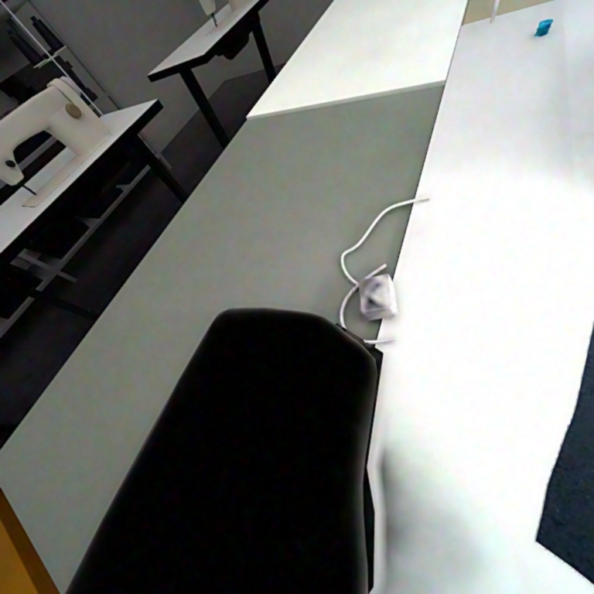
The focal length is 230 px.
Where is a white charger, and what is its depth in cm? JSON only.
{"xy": [373, 289], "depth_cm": 29.4}
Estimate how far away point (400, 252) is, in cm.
33.1
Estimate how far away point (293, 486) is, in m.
0.163
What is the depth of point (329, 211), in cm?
42.6
